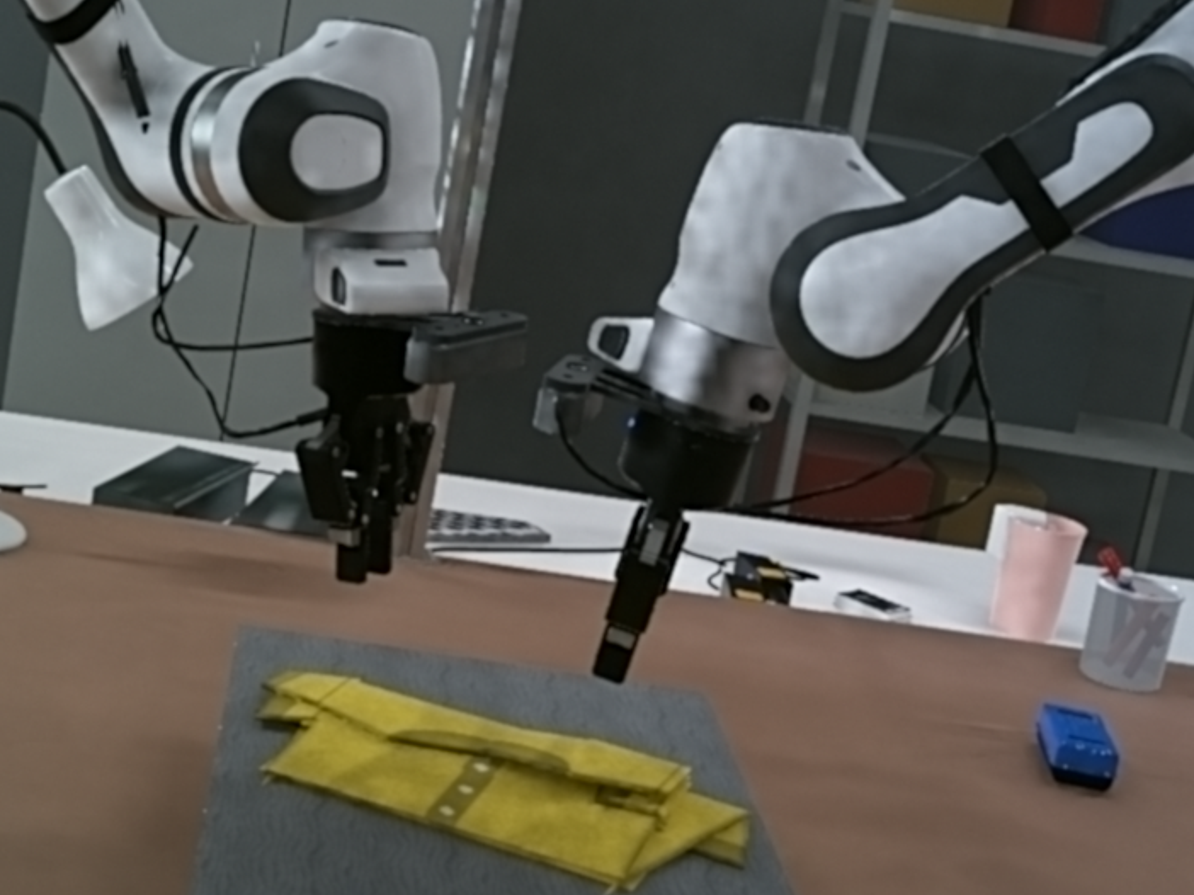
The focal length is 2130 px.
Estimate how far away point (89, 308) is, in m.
1.911
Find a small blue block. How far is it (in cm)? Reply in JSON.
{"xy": [1087, 756], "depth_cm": 182.2}
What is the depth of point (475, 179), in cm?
207.6
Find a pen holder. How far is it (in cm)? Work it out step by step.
Position in the image: (1118, 645)
Edges: (1088, 621), (1171, 642)
Size in the image = sqrt((1171 - 1088)^2 + (642 - 621)^2) = 86 px
True size: about 8.2 cm
Depth = focal length * true size / size in the image = 2130 * 8.2 / 86 = 203.1 cm
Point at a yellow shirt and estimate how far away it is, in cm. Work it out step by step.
Position in the image: (640, 820)
Edges: (253, 716), (744, 861)
Size in the image = sqrt((744 - 253)^2 + (861 - 716)^2) = 512 px
True size: about 33.4 cm
Depth = focal length * true size / size in the image = 2130 * 33.4 / 512 = 138.9 cm
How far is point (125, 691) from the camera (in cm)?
167.1
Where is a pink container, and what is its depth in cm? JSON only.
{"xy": [1038, 555], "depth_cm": 252.3}
